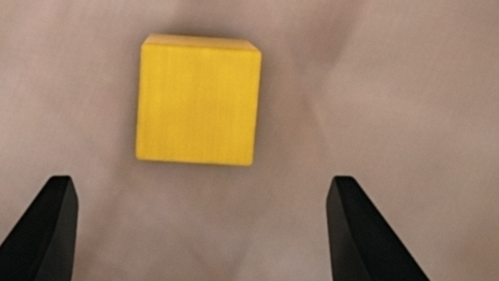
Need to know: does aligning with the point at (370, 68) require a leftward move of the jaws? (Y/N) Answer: N
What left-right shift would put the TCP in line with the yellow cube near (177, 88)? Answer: 0.006 m to the left
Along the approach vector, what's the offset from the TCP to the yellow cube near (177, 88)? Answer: 0.029 m
